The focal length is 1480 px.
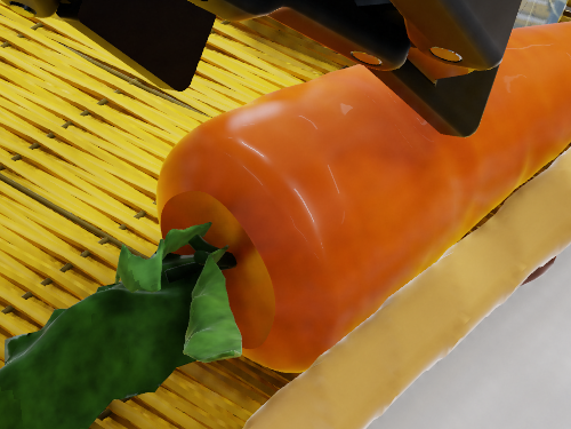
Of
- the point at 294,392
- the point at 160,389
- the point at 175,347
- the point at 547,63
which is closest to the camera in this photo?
the point at 294,392

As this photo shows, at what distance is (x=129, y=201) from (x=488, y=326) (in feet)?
0.284

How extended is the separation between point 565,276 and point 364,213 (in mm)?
73

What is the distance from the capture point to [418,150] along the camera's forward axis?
0.936 ft

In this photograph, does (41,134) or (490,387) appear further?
(41,134)

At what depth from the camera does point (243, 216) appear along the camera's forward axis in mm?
268

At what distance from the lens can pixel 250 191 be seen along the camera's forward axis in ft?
0.878

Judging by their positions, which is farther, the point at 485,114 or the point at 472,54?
the point at 485,114

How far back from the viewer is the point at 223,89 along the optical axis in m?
0.369

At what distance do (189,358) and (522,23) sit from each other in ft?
0.442

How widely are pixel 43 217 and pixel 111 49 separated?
2.16 inches

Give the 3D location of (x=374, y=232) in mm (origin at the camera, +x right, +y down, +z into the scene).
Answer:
(16, 3, 273)

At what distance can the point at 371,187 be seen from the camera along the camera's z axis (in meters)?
0.275

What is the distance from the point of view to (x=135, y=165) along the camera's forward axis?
1.146 ft

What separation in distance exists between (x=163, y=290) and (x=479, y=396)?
0.071 m

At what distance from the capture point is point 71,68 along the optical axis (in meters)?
0.377

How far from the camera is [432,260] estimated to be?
0.297m

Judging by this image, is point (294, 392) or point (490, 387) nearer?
point (294, 392)

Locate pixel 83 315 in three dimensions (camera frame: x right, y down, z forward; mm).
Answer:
(-37, 18, 270)

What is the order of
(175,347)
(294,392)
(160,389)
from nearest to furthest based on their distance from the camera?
(294,392), (175,347), (160,389)

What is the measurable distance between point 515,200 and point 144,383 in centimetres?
7.4

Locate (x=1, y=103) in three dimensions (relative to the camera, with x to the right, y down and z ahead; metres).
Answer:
(-0.070, -0.027, 0.367)

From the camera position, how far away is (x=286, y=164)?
26.8cm
